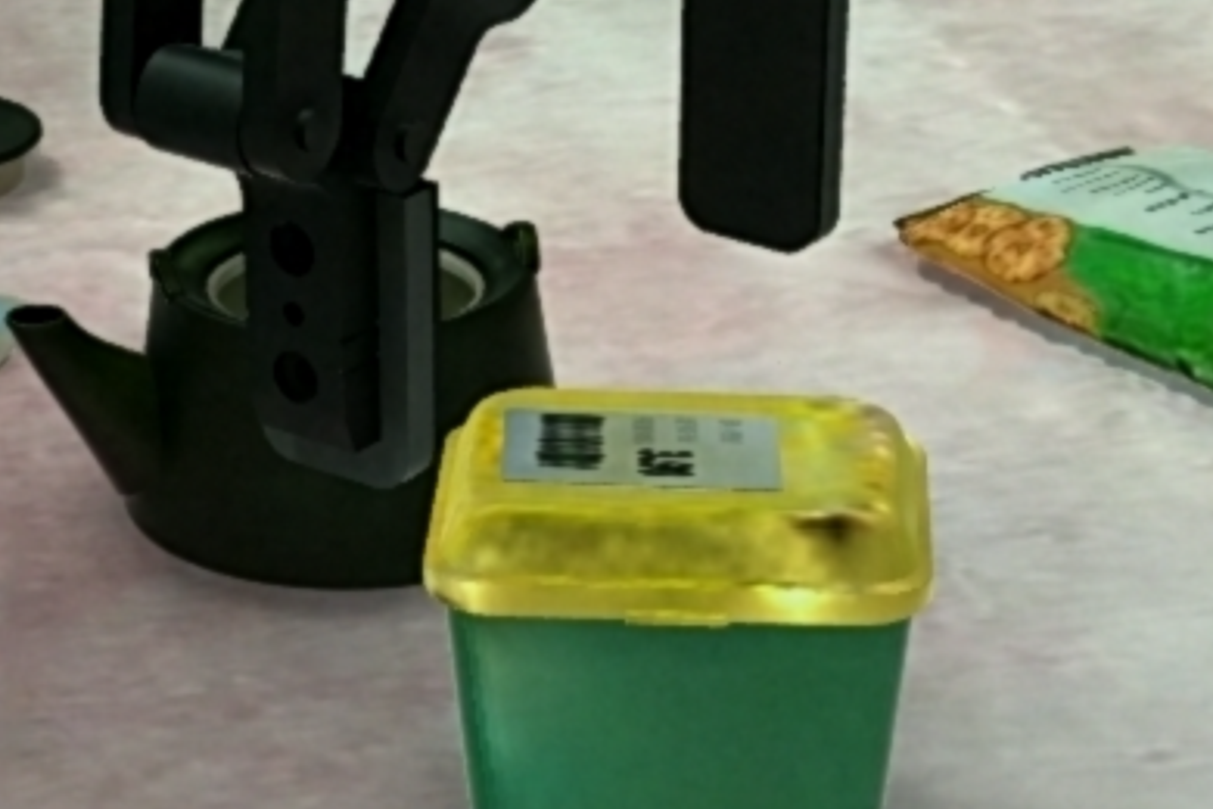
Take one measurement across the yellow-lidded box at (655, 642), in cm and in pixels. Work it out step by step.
Physical size ≈ 8.1 cm
Opposite edges: (448, 638), (907, 649)
Size in the image = √((907 - 448)² + (649 - 638)²) = 459 px
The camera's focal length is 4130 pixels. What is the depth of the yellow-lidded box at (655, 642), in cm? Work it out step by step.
Depth = focal length · physical size / size in the image = 4130 · 8.1 / 459 = 72.9 cm
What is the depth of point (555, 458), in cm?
73.3
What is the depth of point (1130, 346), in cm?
97.2
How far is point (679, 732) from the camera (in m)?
0.733
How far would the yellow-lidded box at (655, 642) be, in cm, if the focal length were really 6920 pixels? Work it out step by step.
Depth = focal length · physical size / size in the image = 6920 · 8.1 / 459 = 122.1 cm
